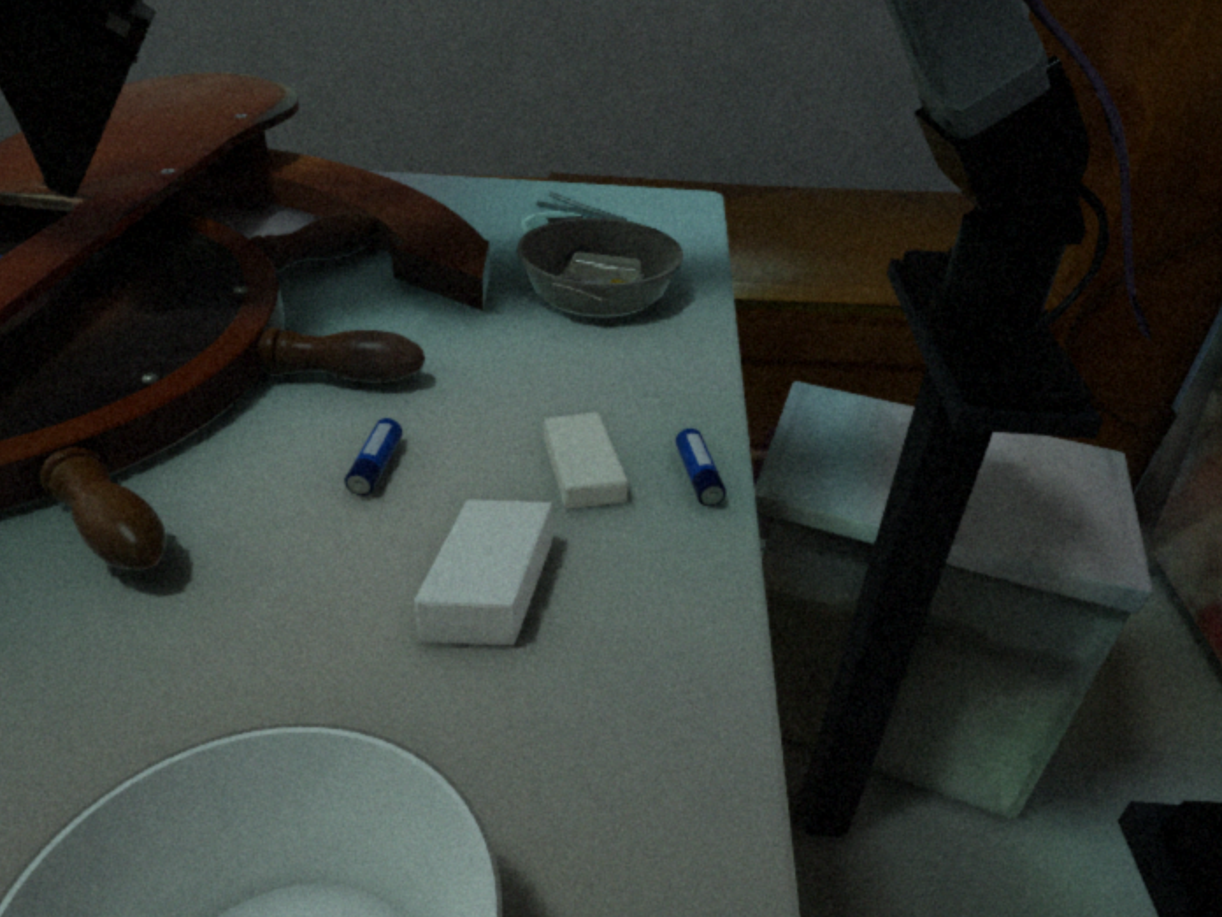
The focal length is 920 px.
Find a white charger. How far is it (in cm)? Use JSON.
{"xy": [453, 605], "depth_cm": 35.4}
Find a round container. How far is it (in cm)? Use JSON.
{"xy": [629, 238], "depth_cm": 65.0}
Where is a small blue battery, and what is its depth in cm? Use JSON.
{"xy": [360, 476], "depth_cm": 43.3}
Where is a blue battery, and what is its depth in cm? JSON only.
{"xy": [701, 482], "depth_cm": 44.0}
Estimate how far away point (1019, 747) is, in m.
0.89
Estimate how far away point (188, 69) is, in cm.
160.0
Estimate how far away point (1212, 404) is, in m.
1.08
